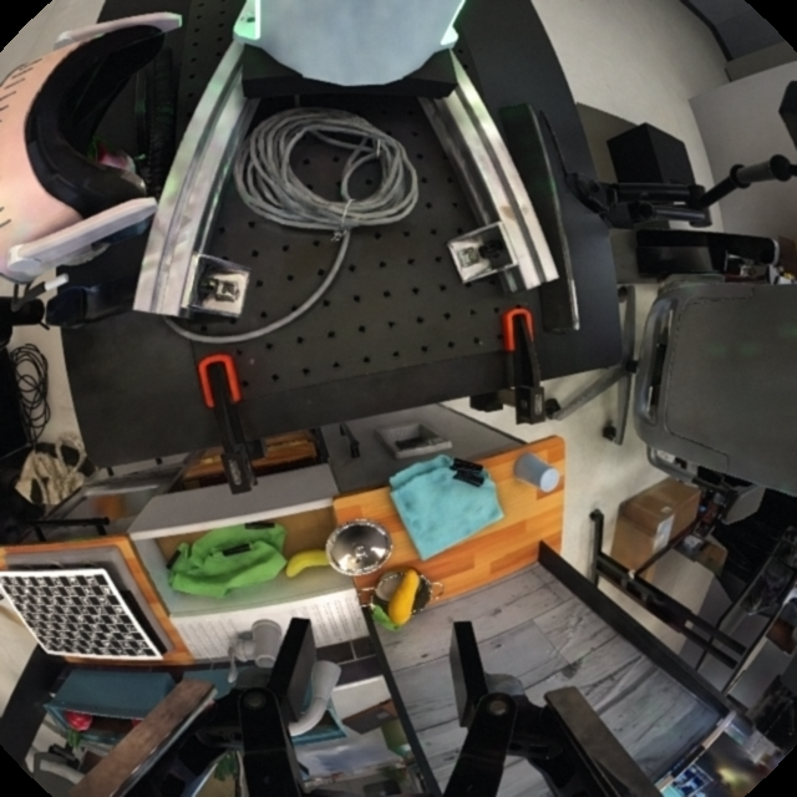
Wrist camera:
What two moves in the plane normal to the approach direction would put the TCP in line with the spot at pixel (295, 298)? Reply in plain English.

Needs 75mm to the left and 147mm up to point at the spot at pixel (295, 298).

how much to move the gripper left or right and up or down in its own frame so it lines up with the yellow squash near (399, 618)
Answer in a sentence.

In gripper coordinates, pointing the fingers straight at the yellow squash near (399, 618) calls for a shift of 7mm to the right and 292mm down.

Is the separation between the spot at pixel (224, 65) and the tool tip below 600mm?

yes

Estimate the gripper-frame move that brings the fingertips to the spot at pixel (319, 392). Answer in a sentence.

You'd move 60mm to the left, 68mm up and 192mm forward.

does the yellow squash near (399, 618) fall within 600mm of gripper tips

yes

